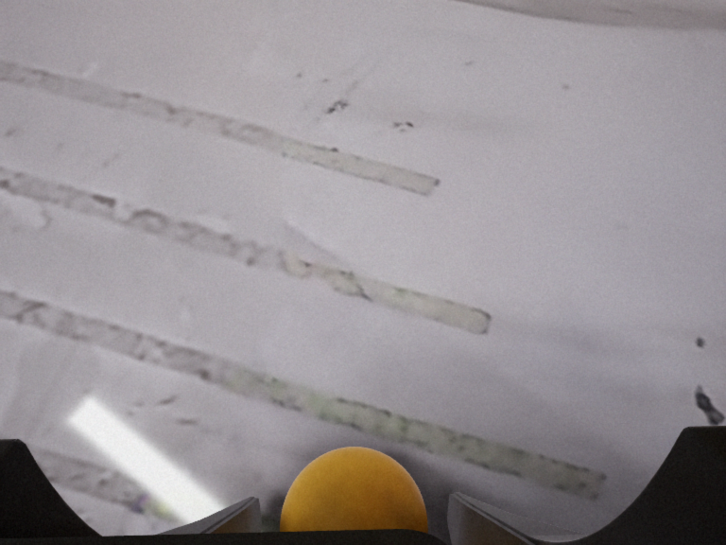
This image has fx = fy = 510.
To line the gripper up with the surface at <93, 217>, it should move 3.8 in left and 2.5 in up.
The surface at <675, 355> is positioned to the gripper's right.
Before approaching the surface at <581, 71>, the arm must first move 3.9 in right and 4.4 in up.
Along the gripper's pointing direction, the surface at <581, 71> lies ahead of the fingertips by 4.8 in.
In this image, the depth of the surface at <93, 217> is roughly 7.5 in.
